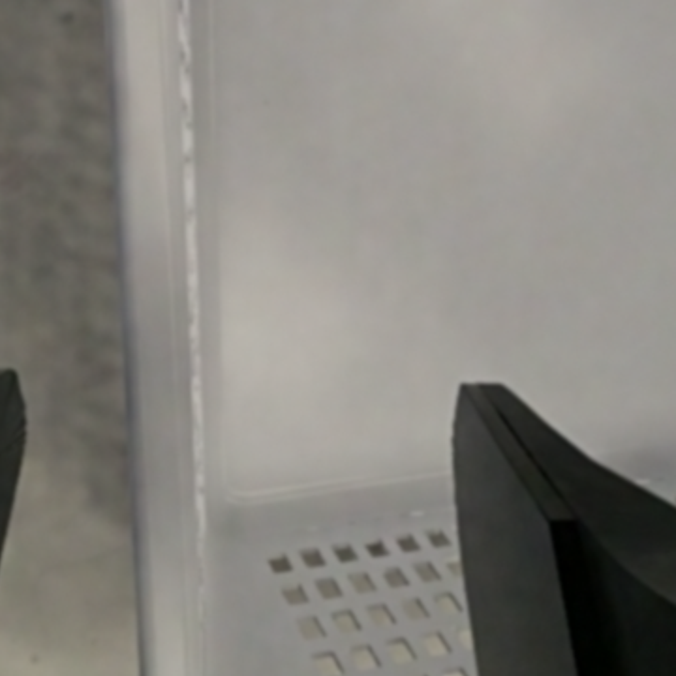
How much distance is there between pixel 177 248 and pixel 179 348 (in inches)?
0.73

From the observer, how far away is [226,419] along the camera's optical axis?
1.034 ft

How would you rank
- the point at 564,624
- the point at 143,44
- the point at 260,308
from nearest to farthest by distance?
the point at 564,624
the point at 143,44
the point at 260,308

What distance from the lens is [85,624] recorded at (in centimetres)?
31.2

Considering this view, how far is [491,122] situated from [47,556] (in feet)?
0.614

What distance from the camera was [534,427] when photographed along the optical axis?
4.92 inches

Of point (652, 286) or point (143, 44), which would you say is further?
point (652, 286)

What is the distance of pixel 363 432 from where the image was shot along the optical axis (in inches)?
13.18

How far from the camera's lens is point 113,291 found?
29.7 cm

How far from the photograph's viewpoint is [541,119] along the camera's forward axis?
1.112 ft

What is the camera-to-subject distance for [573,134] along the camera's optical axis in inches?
13.57

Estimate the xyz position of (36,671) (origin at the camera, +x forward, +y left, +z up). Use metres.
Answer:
(0.309, 0.091, -0.100)

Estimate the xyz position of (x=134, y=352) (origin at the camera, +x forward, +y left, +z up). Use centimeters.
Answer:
(19.4, 3.8, -0.3)

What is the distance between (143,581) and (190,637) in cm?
1.6

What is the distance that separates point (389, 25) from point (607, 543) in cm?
24.8

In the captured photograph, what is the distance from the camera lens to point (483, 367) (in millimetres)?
348

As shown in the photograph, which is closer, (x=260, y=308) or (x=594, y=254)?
(x=260, y=308)
